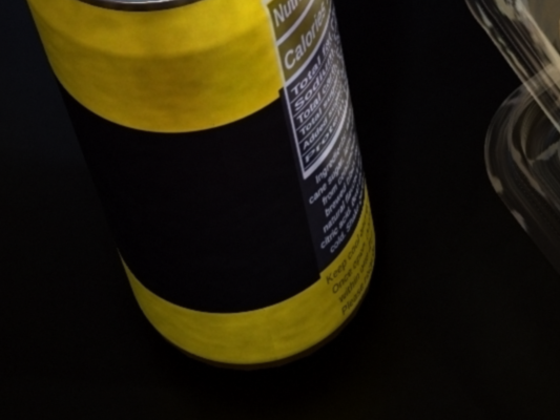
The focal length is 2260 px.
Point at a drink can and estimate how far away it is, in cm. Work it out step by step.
Location: (256, 232)
Endpoints: (85, 160), (353, 113)
Span in pixels = √((353 − 85)² + (160 − 113)²) = 272 px
Physical span ≈ 5.5 cm
Distance from the camera = focal length × physical span ÷ span in pixels = 2260 × 5.5 ÷ 272 = 45.7 cm
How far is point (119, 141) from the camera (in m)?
0.432
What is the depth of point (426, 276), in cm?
52.6
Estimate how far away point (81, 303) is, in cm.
53.1
